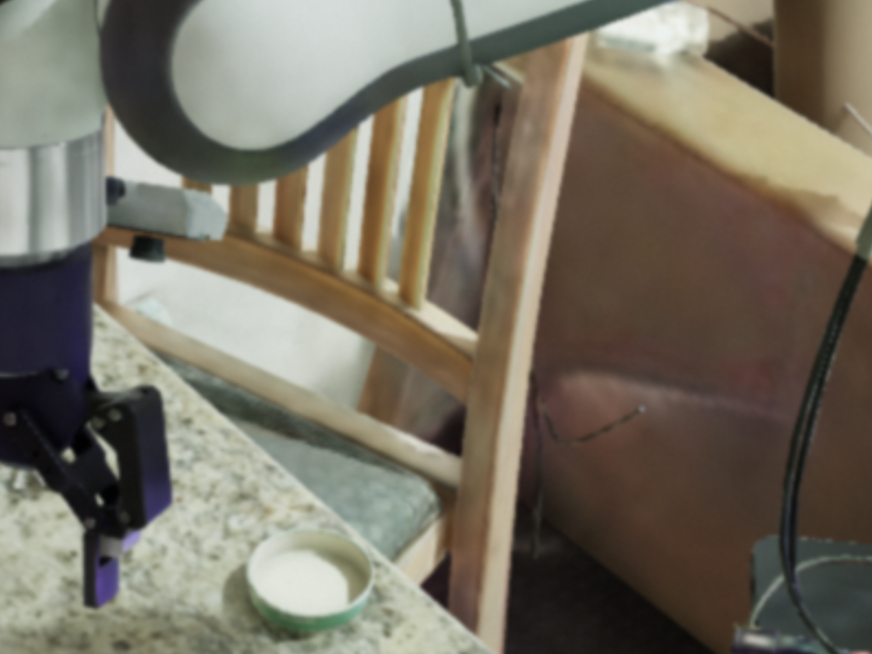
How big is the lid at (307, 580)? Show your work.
Physical size ≈ 7.5 cm
Endpoints: (246, 580), (373, 580)
Size in the image = 373 − 246 = 127 px
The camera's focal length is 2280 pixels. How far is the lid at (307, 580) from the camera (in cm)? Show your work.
Distance = focal length × physical size ÷ size in the image = 2280 × 7.5 ÷ 127 = 134.6 cm
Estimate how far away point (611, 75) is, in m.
2.318
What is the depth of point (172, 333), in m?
2.101
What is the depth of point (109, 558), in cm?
103.4
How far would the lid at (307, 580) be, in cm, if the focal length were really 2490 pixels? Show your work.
Distance = focal length × physical size ÷ size in the image = 2490 × 7.5 ÷ 127 = 147.0 cm
